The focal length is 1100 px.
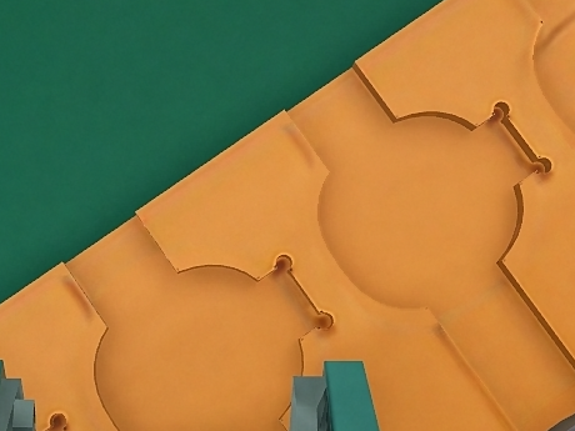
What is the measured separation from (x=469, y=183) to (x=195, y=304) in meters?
0.045

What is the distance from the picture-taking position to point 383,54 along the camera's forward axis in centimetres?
16.7

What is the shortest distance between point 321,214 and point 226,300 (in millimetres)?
19

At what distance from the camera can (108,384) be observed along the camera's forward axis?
0.160m

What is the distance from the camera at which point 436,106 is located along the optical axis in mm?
167

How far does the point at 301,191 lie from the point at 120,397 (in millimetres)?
41

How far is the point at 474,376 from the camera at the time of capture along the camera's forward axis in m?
0.161

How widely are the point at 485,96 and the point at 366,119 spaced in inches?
0.70

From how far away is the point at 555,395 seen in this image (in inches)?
6.50

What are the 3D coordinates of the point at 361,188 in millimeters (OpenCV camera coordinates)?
(11, -4, 167)

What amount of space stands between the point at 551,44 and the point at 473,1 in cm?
1.4

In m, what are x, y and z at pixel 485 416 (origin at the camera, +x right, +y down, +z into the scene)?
(0.028, 0.029, 0.161)

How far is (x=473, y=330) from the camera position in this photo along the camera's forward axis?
0.166 m

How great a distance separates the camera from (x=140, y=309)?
162 mm

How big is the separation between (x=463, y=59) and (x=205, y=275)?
2.00 inches

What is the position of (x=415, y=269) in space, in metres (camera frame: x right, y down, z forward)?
(0.019, 0.008, 0.166)

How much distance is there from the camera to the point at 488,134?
0.170 metres

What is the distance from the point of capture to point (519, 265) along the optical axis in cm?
16.4
